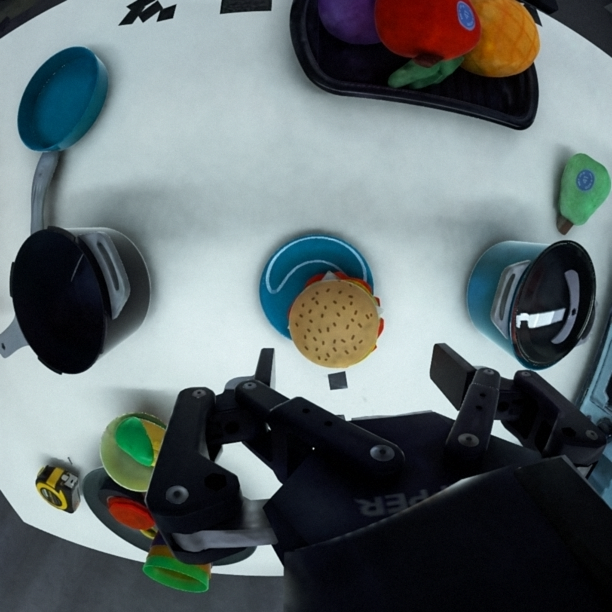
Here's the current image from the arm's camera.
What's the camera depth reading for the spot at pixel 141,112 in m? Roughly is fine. I'd say 0.22 m.
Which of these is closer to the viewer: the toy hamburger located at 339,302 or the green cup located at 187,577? It looks like the toy hamburger is nearer.
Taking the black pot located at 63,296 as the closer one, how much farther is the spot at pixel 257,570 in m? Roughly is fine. The spot at pixel 257,570 is 0.16 m farther back.
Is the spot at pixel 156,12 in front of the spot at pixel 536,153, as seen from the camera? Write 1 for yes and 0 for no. 1
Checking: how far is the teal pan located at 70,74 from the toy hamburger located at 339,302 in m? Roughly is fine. Around 0.36 m, point to point.
